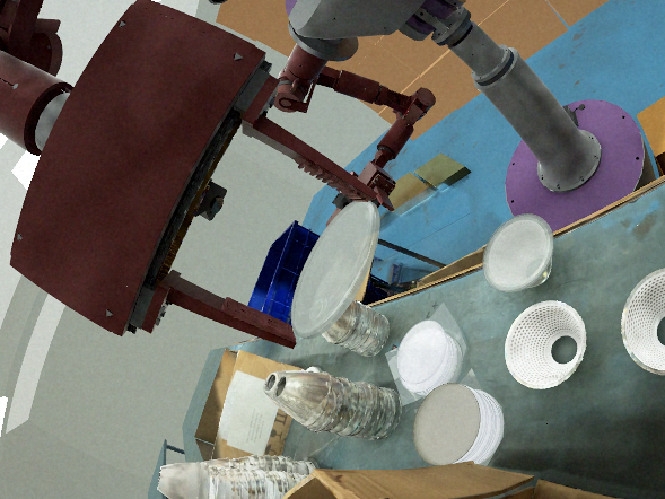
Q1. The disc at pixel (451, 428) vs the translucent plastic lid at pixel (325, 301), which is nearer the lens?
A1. The translucent plastic lid.

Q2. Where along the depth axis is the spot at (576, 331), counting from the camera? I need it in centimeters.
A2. 20.2 centimetres.

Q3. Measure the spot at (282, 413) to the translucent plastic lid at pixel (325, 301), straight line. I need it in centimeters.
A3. 55.2 centimetres.

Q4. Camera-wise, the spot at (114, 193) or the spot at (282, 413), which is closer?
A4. The spot at (114, 193).

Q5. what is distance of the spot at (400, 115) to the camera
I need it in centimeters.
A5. 90.1 centimetres.

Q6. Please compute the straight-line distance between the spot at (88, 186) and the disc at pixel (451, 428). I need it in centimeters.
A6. 33.2 centimetres.

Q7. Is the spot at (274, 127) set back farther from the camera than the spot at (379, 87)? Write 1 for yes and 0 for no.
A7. 0

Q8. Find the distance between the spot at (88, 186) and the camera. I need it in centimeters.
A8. 11.0 centimetres.

